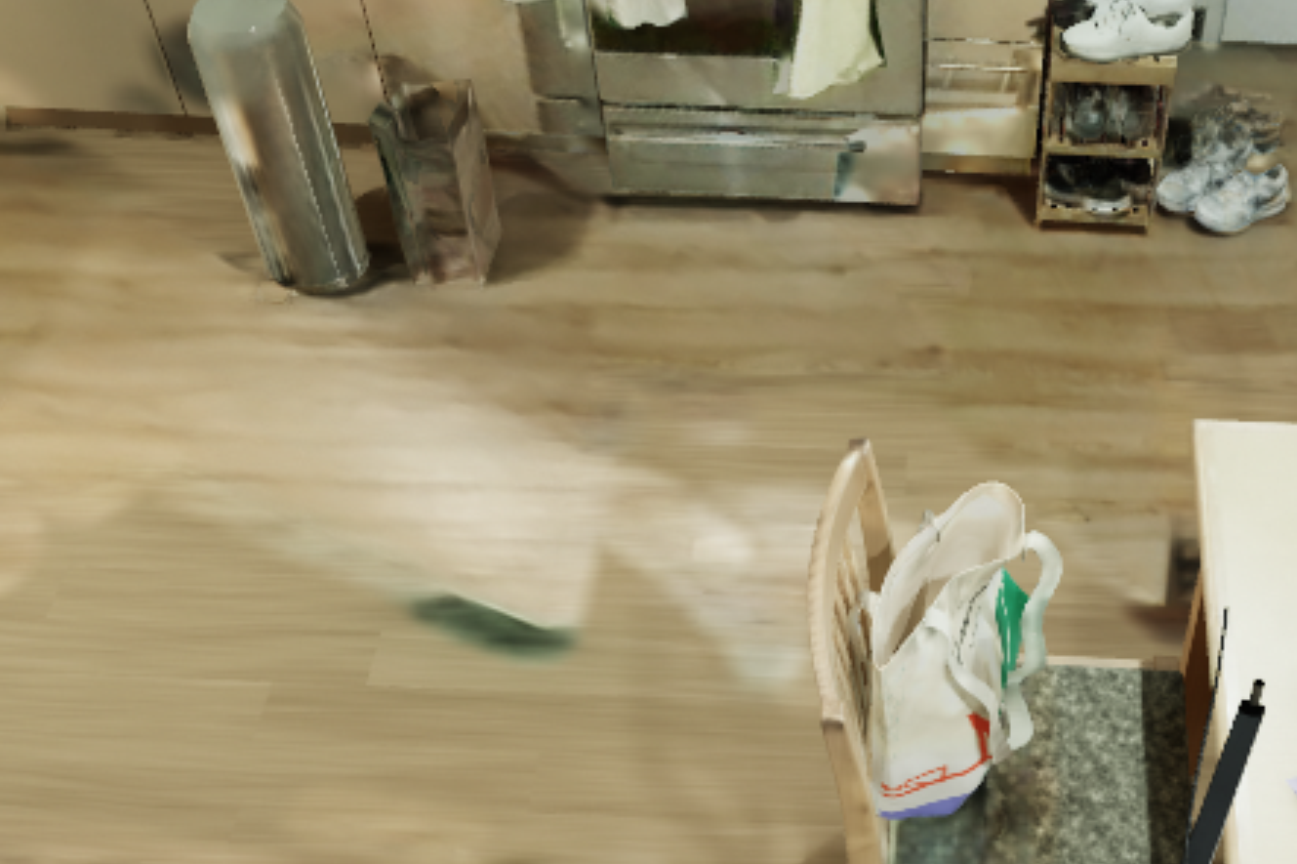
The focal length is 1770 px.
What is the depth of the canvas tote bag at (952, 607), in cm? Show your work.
Physical span ~ 46.3 cm
Edges: (919, 816), (972, 489)
Apparent span = sqrt((972 - 919)**2 + (816 - 489)**2) = 331 px
Depth = focal length * physical span / apparent span = 1770 * 46.3 / 331 = 247.6 cm
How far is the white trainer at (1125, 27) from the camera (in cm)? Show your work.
Physical span ~ 24.9 cm
Edges: (1069, 27), (1191, 27)
Apparent span = 1191 - 1069 = 122 px
Depth = focal length * physical span / apparent span = 1770 * 24.9 / 122 = 361.3 cm
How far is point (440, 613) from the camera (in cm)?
329.4
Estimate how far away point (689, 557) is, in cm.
337.3
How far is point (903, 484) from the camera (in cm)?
348.8
